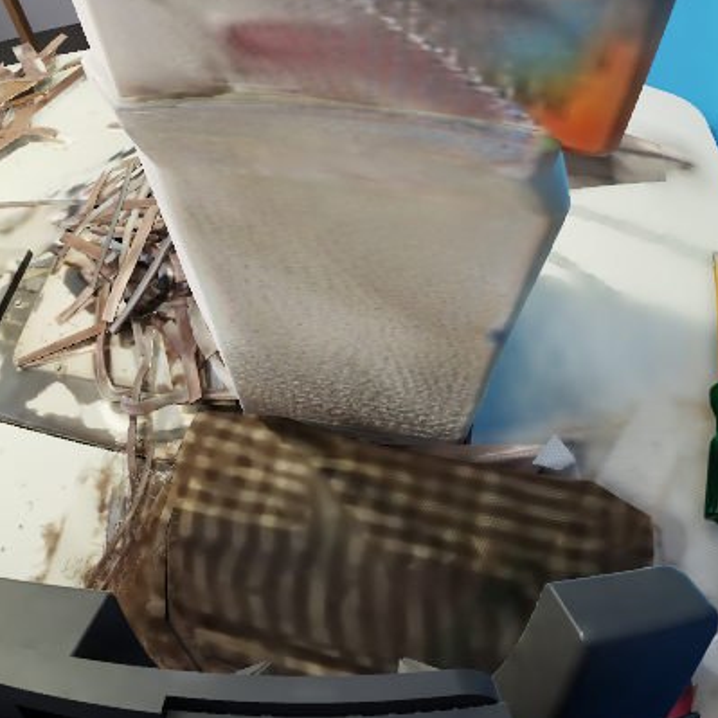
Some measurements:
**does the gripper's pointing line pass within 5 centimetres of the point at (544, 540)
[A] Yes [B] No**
[B] No

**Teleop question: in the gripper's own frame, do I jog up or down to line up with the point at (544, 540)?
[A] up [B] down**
[B] down

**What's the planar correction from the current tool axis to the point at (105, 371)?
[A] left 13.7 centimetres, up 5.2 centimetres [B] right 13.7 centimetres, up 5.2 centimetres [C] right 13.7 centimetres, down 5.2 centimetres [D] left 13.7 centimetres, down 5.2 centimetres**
[A] left 13.7 centimetres, up 5.2 centimetres

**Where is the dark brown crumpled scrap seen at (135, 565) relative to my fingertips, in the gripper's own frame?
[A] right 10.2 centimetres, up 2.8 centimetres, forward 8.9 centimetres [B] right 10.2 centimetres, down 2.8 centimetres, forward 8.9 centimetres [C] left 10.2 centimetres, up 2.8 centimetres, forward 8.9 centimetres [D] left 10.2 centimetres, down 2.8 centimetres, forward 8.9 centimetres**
[D] left 10.2 centimetres, down 2.8 centimetres, forward 8.9 centimetres

